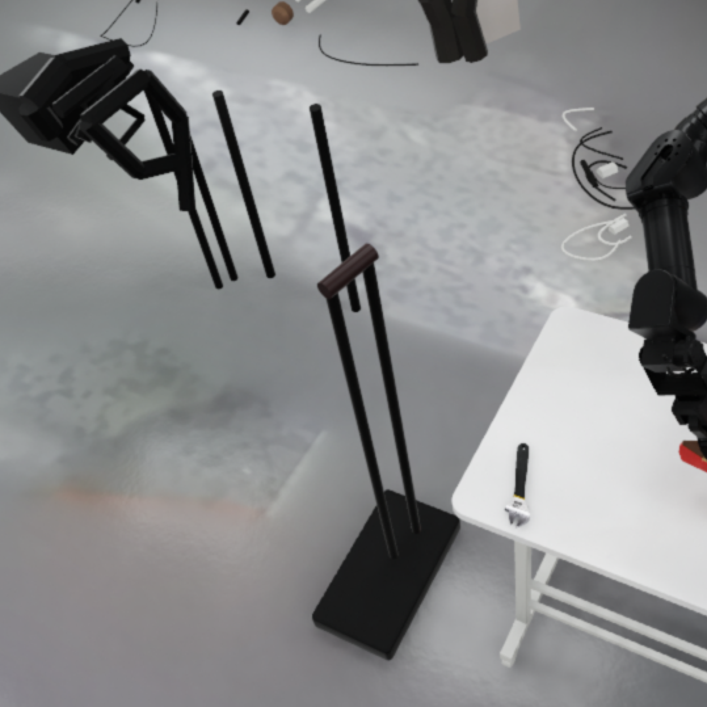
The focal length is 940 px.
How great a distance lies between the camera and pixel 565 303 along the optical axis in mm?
3140

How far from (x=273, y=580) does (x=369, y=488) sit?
1.289ft

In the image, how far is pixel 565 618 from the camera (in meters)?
2.25

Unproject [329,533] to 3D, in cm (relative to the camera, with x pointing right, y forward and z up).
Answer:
(-6.8, 270.2, -52.1)

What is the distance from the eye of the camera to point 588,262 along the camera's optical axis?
3.25 m

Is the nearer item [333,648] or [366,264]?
[366,264]

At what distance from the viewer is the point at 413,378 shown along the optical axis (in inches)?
119.21

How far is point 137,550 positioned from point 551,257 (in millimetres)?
1701

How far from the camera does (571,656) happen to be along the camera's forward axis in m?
2.37

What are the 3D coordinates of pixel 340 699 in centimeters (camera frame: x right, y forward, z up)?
(-3.4, 238.1, -88.8)

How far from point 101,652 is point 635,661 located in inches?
55.96

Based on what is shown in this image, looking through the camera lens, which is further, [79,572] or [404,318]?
[404,318]

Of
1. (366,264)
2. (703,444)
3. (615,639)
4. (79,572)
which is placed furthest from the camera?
(79,572)

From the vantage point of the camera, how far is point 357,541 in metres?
2.60

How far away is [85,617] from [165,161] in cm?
137.8

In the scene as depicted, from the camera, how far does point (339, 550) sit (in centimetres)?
266.2

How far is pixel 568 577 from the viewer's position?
250.9cm
